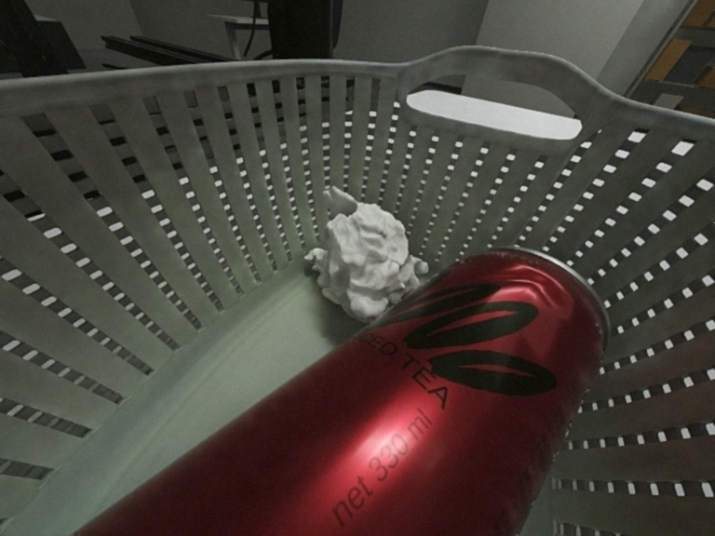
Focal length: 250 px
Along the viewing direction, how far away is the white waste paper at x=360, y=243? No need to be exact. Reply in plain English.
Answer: It's roughly 9 cm from the lens.
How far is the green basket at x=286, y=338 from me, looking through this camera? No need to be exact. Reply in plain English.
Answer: About 11 cm from the camera.
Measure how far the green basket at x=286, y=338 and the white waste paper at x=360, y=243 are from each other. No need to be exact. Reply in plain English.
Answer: Close to 6 cm.
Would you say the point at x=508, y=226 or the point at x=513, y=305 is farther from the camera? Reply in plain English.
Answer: The point at x=508, y=226, I'd say.
